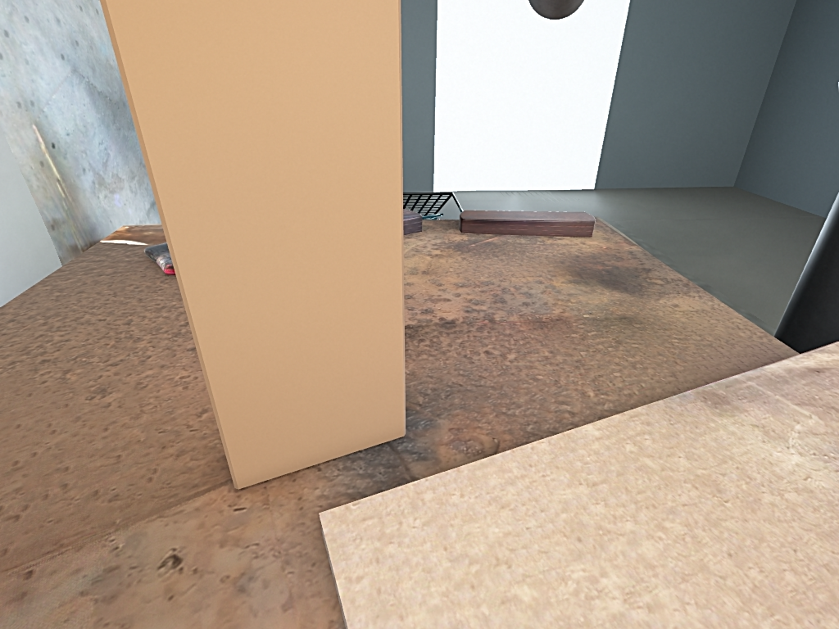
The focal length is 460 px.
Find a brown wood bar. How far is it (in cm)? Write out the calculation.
Pixel: (553, 228)
Endpoints: (459, 222), (594, 224)
Size in pixels = √((594 - 459)² + (224 - 222)²) = 135 px
True size ≈ 20.5 cm
Distance from the camera = focal length · true size / size in pixels = 460 · 20.5 / 135 = 69.9 cm
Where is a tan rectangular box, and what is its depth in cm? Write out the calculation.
Pixel: (262, 142)
Endpoints: (167, 245), (402, 180)
Size in pixels = √((402 - 167)² + (245 - 180)²) = 244 px
True size ≈ 11.5 cm
Distance from the camera = focal length · true size / size in pixels = 460 · 11.5 / 244 = 21.7 cm
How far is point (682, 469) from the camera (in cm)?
27.7
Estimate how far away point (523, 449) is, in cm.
29.1
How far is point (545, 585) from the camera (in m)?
0.216
